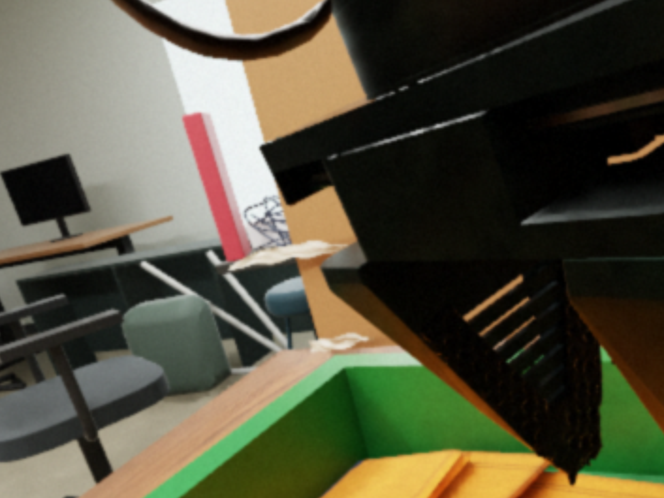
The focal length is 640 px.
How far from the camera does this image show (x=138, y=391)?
1.652 m

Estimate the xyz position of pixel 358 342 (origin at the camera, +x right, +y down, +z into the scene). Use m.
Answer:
(0.030, 0.103, 0.689)

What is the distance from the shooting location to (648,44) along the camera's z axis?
0.202ft

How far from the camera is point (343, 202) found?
4.66 inches

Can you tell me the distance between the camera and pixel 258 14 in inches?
25.68

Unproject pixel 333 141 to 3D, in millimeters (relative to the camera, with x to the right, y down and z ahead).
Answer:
(1, -17, 115)

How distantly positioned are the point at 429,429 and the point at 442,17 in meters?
0.343

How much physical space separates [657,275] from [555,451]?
3.63 inches

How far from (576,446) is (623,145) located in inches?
3.54

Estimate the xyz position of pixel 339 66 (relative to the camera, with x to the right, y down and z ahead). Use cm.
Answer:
(1.1, -16.1, 62.9)

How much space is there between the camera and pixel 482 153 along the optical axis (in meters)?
0.084

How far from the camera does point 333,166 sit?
0.115 metres

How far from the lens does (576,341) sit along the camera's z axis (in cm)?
15.0

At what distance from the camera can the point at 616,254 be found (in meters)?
0.072

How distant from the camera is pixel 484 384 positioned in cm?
13.6
